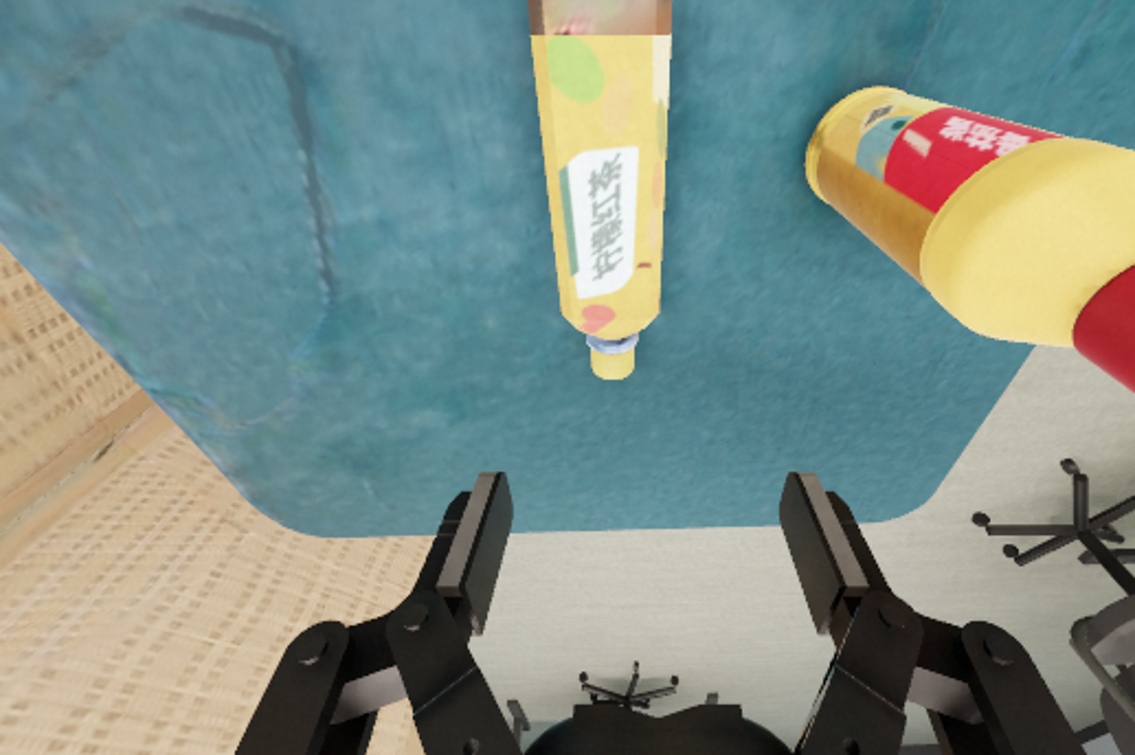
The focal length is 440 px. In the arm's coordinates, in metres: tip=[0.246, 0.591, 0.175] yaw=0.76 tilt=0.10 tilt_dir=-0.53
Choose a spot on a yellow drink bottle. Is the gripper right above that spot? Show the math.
Yellow drink bottle: at (620, 152)
Where the gripper would land: (633, 291)
Gap right in the picture ~ -0.007 m
Gap up in the picture ~ 0.069 m
Picture right, in the arm's axes = (cos(yaw), sin(yaw)) = (cos(0.76), sin(0.76)) = (0.725, 0.689)
Picture up, in the arm's axes = (-sin(yaw), cos(yaw)) = (-0.689, 0.725)
Move = gap right * picture right + gap up * picture up = -0.007 * (0.725, 0.689) + 0.069 * (-0.689, 0.725) = (-0.053, 0.045) m
New position = tip + move = (0.246, 0.591) + (-0.053, 0.045) = (0.193, 0.636) m
Length of the move = sqrt((-0.053)**2 + 0.045**2) = 0.070 m
Lined up (within 0.02 m)? 0.070 >= 0.02, so no
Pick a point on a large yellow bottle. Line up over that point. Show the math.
Large yellow bottle: at (1059, 213)
Where the gripper would land: (633, 291)
Gap right in the picture ~ 0.108 m
Gap up in the picture ~ 0.076 m
Picture right, in the arm's axes = (cos(yaw), sin(yaw)) = (cos(0.76), sin(0.76)) = (0.725, 0.689)
Picture up, in the arm's axes = (-sin(yaw), cos(yaw)) = (-0.689, 0.725)
Move = gap right * picture right + gap up * picture up = 0.108 * (0.725, 0.689) + 0.076 * (-0.689, 0.725) = (0.026, 0.130) m
New position = tip + move = (0.246, 0.591) + (0.026, 0.130) = (0.272, 0.721) m
Length of the move = sqrt(0.026**2 + 0.130**2) = 0.133 m
Lined up already (within 0.02 m)? 0.133 >= 0.02, so no
